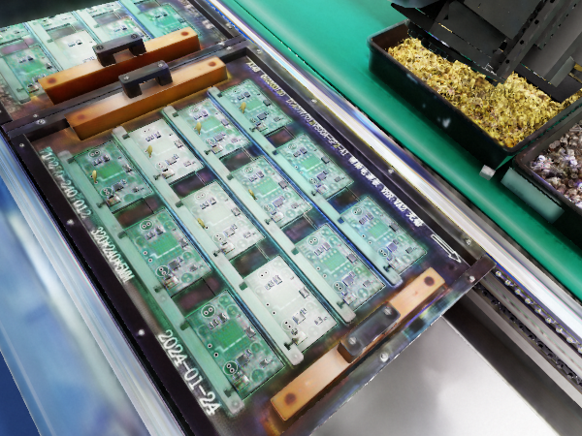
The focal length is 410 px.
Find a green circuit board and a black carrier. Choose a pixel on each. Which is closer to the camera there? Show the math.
Green circuit board: pixel (151, 237), depth ≈ 29.7 cm
Black carrier: pixel (375, 326), depth ≈ 24.5 cm
Depths: 24.5 < 29.7
Closer: black carrier
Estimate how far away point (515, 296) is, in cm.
31.8
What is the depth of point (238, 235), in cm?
30.6
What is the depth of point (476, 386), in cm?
37.0
